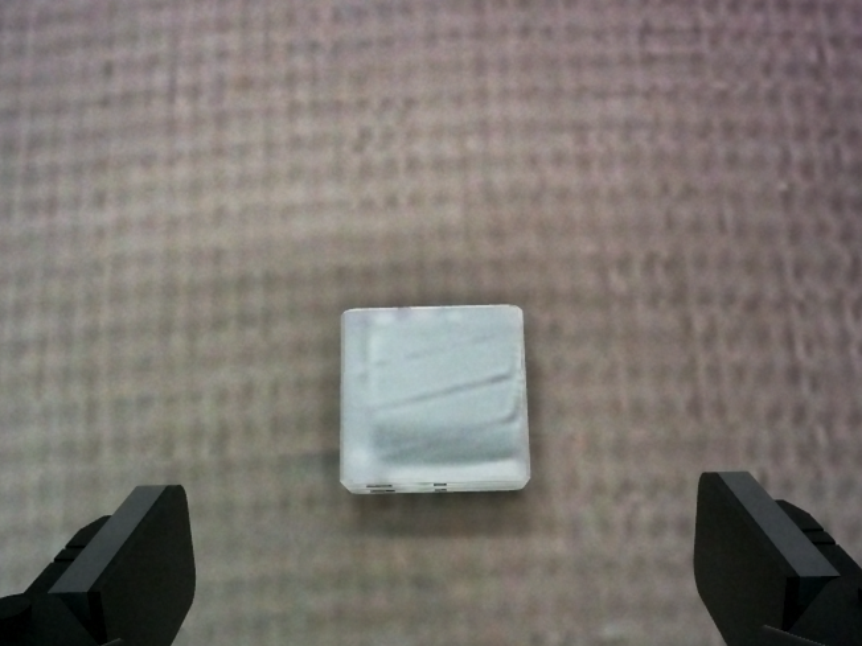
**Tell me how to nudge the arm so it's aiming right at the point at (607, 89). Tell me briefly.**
2.2 in to the right and 3.0 in up, roughly.

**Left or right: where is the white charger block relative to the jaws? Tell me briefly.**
Left.

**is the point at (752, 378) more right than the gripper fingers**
Yes.

